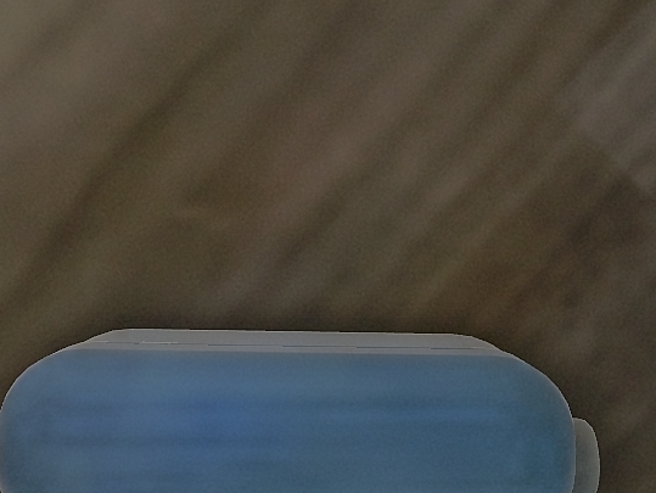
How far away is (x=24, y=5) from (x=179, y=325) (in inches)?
1.58

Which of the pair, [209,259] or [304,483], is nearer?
[304,483]

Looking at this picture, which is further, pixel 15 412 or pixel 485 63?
pixel 485 63

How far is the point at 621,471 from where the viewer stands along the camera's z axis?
0.105 m

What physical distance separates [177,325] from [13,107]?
3.1 centimetres

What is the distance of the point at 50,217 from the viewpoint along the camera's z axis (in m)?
0.104

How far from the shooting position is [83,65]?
0.103m

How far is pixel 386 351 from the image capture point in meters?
0.083

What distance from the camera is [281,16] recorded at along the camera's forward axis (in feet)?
0.340

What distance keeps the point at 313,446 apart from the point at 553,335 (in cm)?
4.1

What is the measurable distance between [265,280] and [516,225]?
29 millimetres

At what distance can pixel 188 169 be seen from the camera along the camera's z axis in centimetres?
10.4

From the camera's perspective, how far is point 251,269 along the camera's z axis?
0.104m

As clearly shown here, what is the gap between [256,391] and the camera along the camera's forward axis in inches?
2.97

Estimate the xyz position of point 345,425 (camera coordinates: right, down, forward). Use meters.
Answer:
(0.001, 0.014, 0.075)

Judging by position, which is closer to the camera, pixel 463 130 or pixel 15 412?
pixel 15 412

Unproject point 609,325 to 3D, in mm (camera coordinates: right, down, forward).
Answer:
(32, 9, 105)

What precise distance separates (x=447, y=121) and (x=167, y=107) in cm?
3.2

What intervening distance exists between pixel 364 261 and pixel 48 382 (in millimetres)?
41

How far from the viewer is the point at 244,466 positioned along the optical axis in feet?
0.244

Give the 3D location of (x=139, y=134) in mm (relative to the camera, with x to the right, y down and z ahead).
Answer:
(-21, -13, 104)
